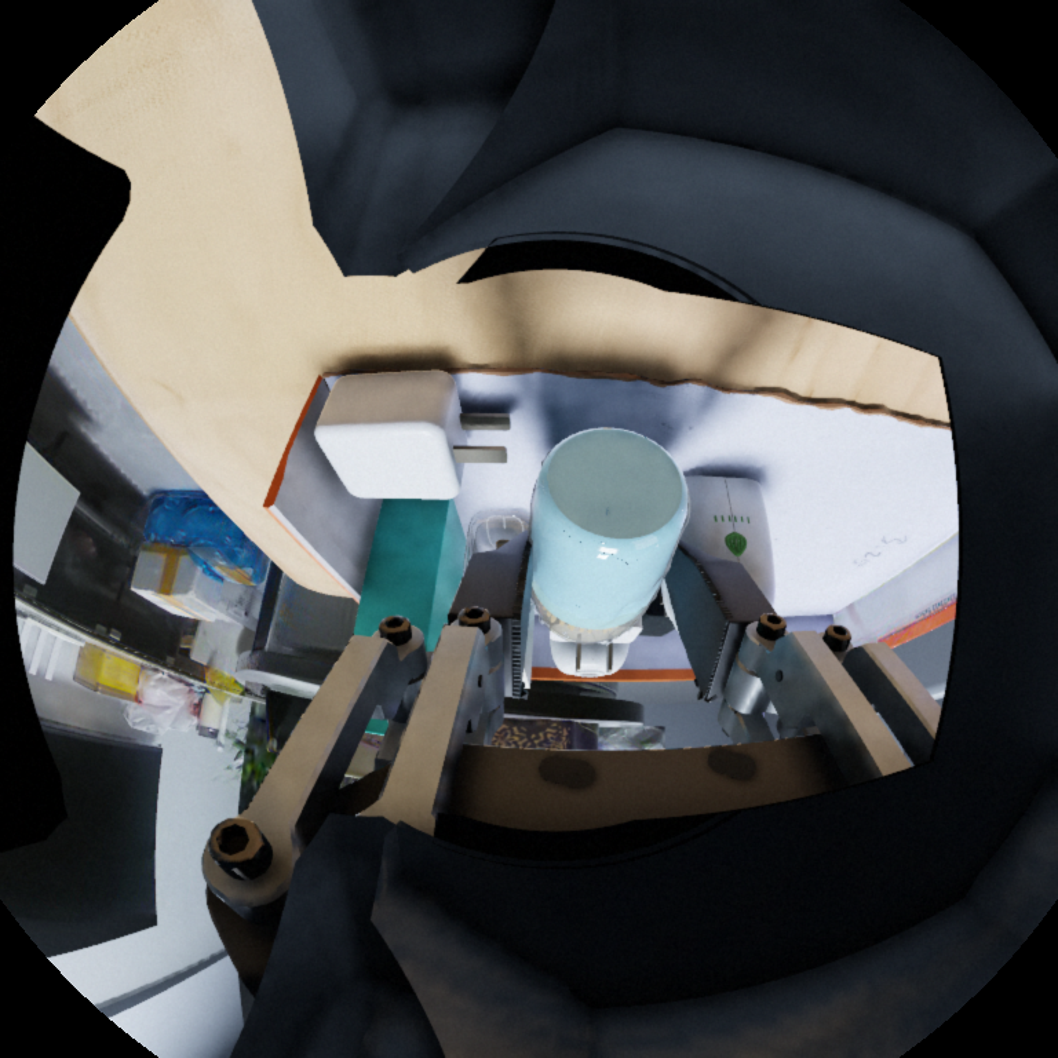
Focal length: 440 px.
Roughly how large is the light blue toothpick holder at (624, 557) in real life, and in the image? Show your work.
Actual span ≈ 5.0 cm
Opposite edges: (567, 611), (637, 434)
Span in pixels = sqrt((637 - 567)^2 + (611 - 434)^2) = 190 px
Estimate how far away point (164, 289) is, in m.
0.085
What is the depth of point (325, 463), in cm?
12.6
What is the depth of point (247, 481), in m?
0.176
